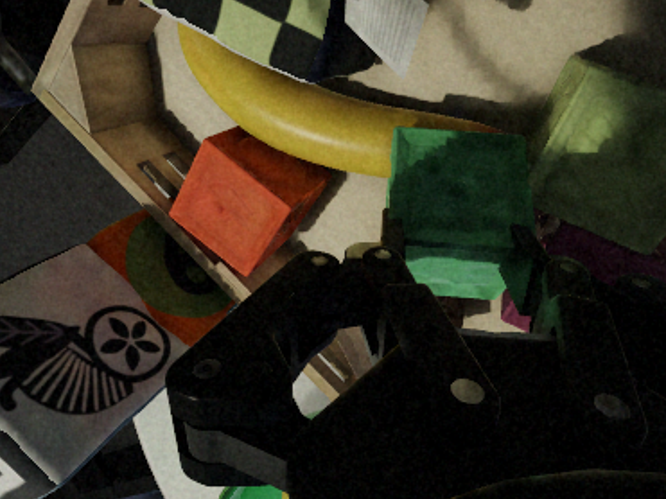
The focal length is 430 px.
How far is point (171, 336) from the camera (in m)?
0.222
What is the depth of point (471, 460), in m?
0.071
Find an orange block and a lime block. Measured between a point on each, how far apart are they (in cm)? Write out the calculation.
Orange block: at (225, 210), depth ≈ 21.8 cm
Lime block: at (622, 137), depth ≈ 15.1 cm
Difference across the image ≈ 16.3 cm
Depth difference = 21.8 - 15.1 = 6.7 cm
Distance = sqrt(difference across the image^2 + depth difference^2) = sqrt(16.3^2 + 6.7^2) = 17.6 cm
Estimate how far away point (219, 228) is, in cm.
22.3
